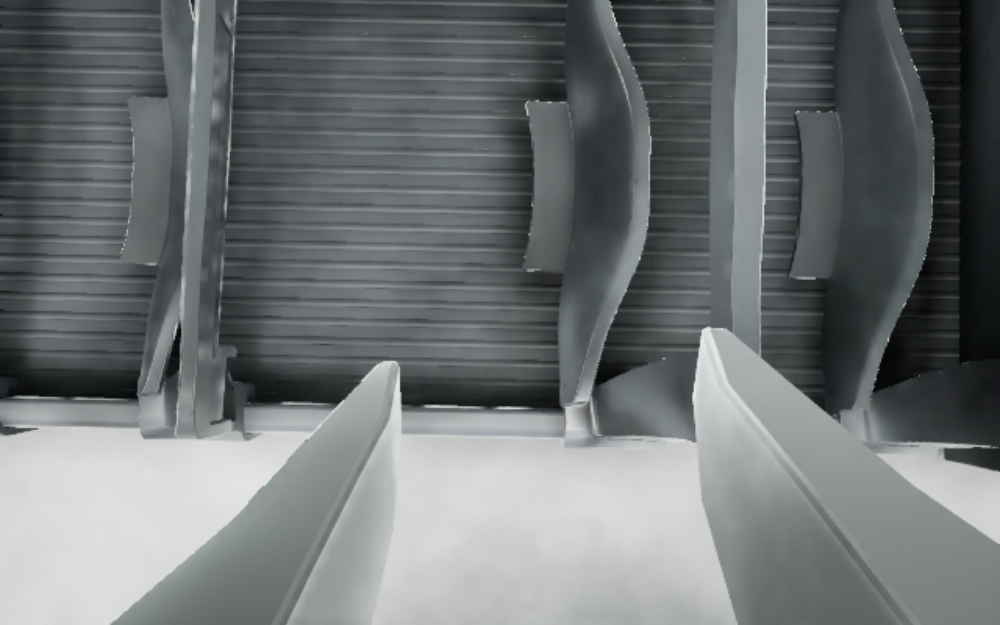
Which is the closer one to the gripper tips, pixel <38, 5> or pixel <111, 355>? Pixel <111, 355>
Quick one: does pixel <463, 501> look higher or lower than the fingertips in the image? Lower
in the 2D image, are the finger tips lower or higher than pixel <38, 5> Lower
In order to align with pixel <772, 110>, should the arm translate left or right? Right
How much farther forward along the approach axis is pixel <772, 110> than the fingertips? About 4.7 in
